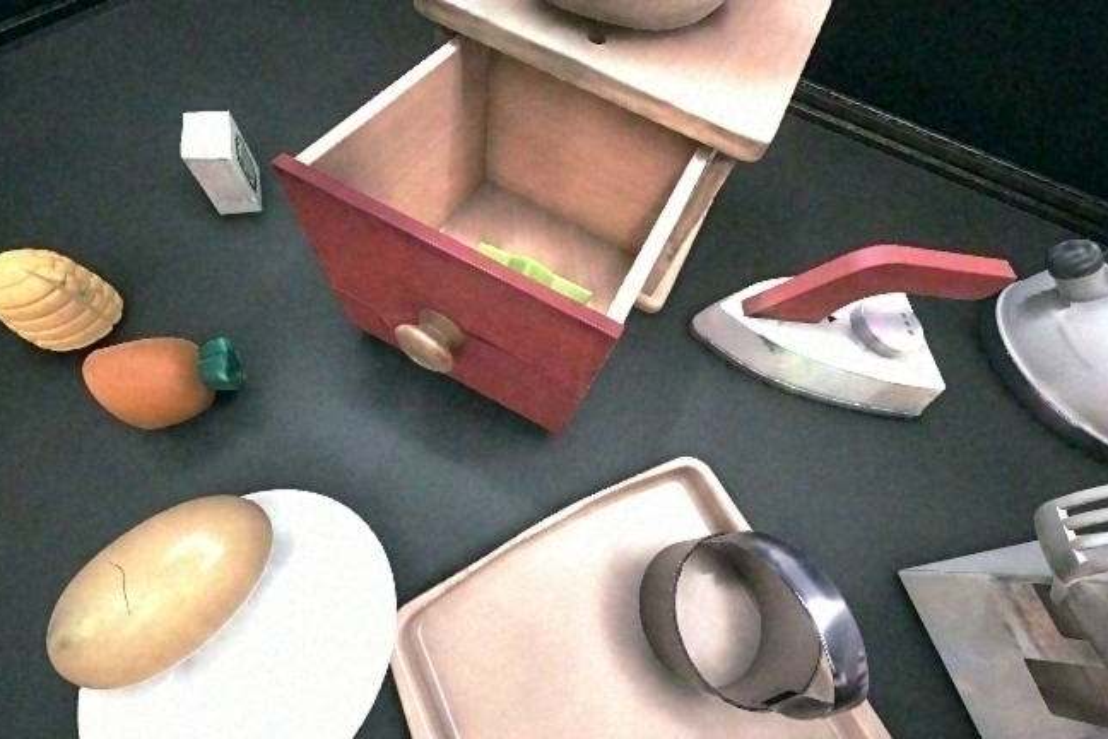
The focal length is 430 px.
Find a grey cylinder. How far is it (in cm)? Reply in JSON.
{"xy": [782, 597], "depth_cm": 16.6}
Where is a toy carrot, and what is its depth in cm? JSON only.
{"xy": [171, 366], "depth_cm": 15.9}
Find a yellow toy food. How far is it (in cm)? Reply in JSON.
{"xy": [17, 296], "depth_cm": 16.6}
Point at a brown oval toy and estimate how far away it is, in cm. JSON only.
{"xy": [180, 573], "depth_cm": 12.4}
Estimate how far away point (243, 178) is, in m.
0.22
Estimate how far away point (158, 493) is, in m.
0.17
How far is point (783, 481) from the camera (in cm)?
21.1
